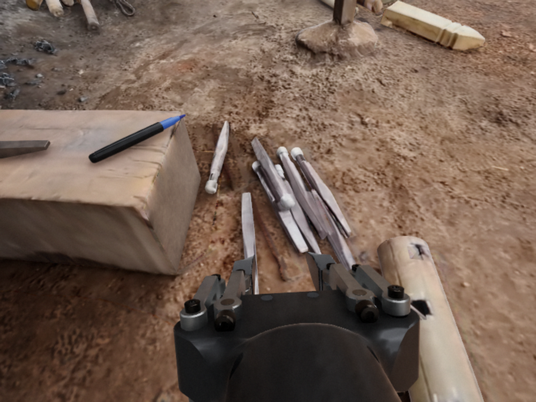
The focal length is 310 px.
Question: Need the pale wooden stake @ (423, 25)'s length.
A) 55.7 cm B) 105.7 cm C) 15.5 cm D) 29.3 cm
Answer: D

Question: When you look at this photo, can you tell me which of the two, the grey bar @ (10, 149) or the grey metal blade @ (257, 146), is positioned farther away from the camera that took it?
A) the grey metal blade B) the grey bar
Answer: A

